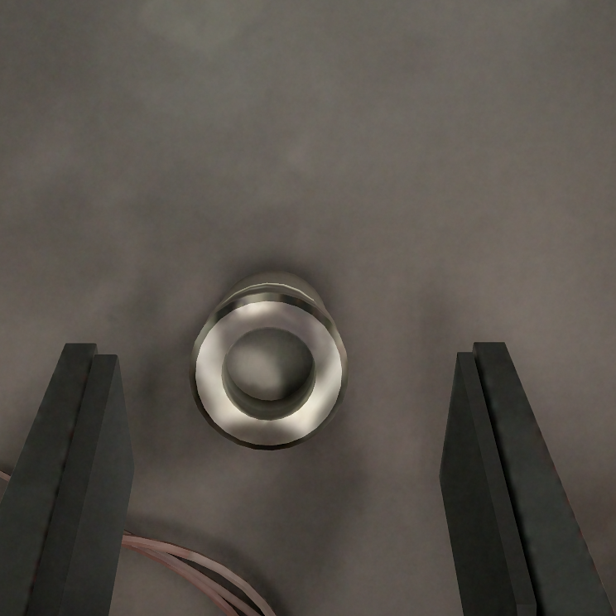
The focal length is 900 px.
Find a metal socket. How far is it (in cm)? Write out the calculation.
Position in the image: (267, 322)
Opposite edges: (191, 392), (338, 333)
Size in pixels = √((338 - 191)² + (392 - 333)²) = 158 px
True size ≈ 2.1 cm
Depth = focal length · true size / size in pixels = 900 · 2.1 / 158 = 12.0 cm
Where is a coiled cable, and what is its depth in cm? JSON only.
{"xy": [218, 591], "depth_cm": 17.0}
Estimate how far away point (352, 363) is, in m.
0.167
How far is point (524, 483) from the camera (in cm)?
10.0
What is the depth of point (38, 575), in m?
0.092
